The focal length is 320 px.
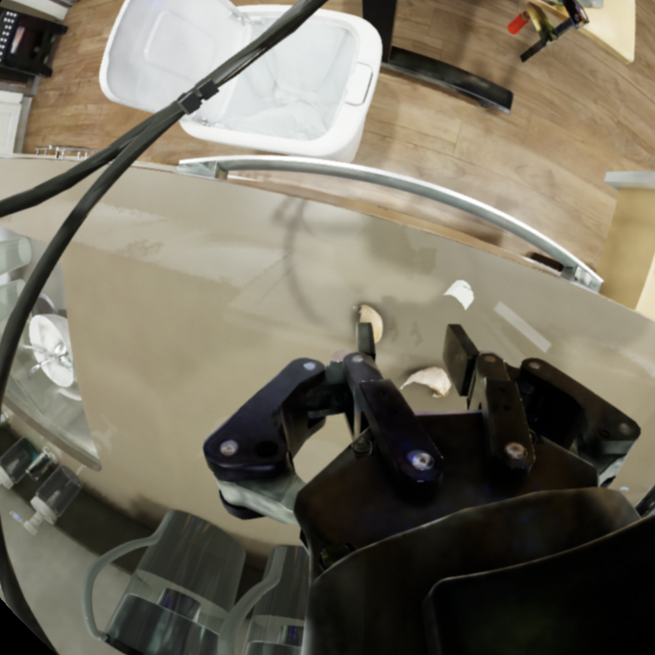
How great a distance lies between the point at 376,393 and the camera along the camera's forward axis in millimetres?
94

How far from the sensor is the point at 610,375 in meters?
0.250

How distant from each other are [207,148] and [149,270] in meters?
1.042

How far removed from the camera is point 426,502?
0.210 feet

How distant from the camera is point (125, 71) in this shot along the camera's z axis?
0.303 metres

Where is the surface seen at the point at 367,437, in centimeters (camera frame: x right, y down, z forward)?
(1.1, 3.1, 8.6)

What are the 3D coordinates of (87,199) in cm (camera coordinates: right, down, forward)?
(-6.8, -3.3, 6.7)

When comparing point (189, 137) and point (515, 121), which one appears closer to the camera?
point (515, 121)

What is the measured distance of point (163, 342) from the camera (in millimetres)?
290

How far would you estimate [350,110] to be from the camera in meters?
0.467

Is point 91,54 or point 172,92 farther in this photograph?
point 91,54

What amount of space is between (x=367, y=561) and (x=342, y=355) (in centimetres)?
10.0

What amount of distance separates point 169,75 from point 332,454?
630 mm

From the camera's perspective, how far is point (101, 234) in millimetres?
254

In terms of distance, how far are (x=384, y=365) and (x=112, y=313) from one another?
0.279 m

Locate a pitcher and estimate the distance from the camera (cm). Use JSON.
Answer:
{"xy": [172, 599], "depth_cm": 27.4}

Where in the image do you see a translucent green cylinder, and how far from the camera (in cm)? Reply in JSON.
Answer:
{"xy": [4, 262], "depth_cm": 43.1}

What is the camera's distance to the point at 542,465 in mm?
67

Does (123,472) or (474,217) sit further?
(474,217)
